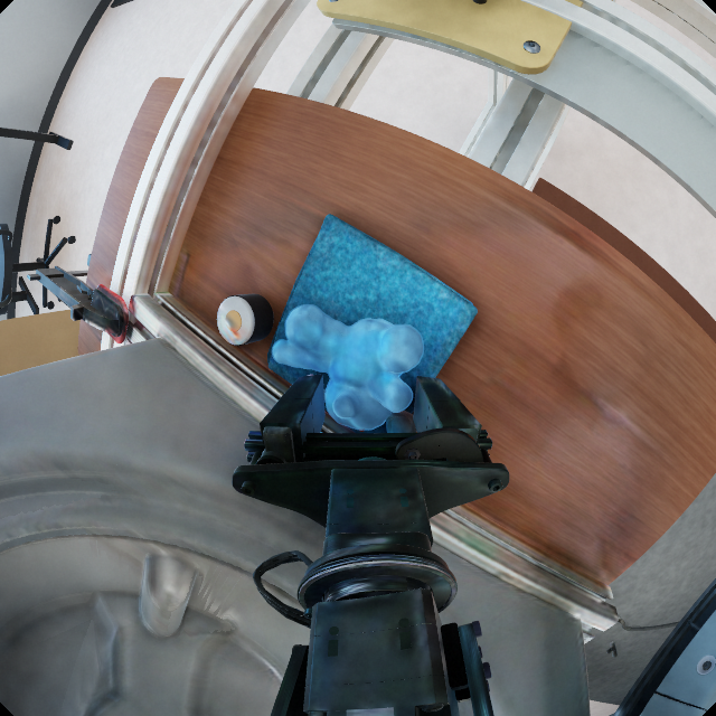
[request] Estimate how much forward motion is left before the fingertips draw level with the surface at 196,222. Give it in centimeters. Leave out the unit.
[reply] 10.0
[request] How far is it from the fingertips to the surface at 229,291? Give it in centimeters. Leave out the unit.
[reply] 13.1
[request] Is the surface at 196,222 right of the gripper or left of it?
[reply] left
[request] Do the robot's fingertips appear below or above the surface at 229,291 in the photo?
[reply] below
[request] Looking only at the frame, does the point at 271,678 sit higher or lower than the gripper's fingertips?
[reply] lower
